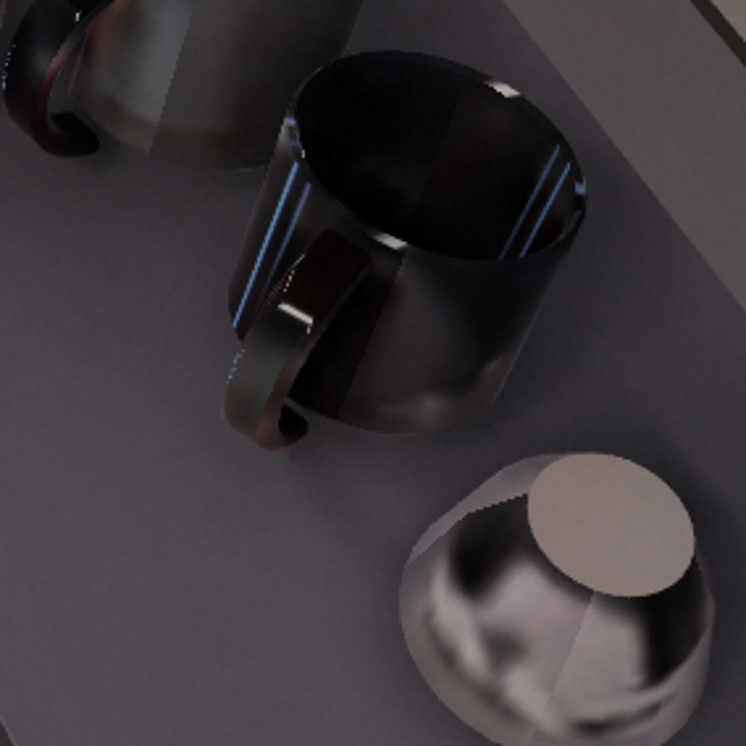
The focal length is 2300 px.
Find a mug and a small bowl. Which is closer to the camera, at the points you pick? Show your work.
Mug: at (408, 158), depth ~ 64.7 cm
Small bowl: at (597, 592), depth ~ 56.0 cm
Depths: 56.0 < 64.7
Answer: small bowl
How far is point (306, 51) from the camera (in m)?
0.637
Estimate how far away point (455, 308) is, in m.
0.585
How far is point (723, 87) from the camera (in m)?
0.298
